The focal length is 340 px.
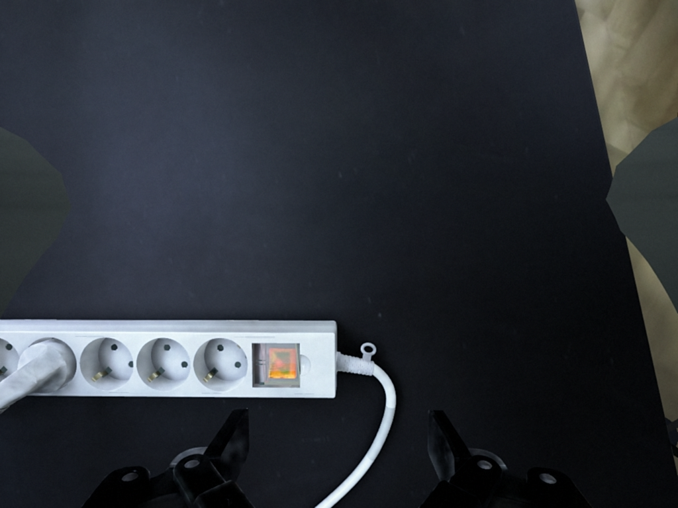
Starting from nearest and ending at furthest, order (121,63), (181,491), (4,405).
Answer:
(181,491), (4,405), (121,63)

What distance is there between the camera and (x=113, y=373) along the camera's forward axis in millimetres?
263

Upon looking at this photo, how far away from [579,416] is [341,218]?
0.259 metres

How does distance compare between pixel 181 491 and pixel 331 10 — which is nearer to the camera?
pixel 181 491

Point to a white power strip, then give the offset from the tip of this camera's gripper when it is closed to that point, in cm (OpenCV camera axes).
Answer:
[170, 359], offset (-13.2, -0.1, 8.7)

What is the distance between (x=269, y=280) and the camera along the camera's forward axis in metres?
0.281

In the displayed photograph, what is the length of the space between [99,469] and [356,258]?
0.943 ft

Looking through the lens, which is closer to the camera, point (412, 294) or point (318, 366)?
point (318, 366)

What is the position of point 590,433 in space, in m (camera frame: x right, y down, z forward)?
(0.211, 0.151, 0.282)

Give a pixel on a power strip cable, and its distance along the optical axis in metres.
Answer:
(381,438), 0.273 metres

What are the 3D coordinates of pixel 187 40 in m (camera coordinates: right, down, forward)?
(-0.124, -0.174, 0.273)

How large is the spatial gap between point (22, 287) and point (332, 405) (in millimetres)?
282

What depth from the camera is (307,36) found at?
0.891 feet

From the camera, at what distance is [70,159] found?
27.9 cm

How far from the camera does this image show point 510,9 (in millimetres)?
268

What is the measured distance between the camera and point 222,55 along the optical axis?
10.76 inches

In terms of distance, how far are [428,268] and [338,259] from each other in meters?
0.076

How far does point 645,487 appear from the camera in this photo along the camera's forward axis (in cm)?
28.3

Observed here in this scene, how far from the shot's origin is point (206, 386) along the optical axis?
9.64 inches
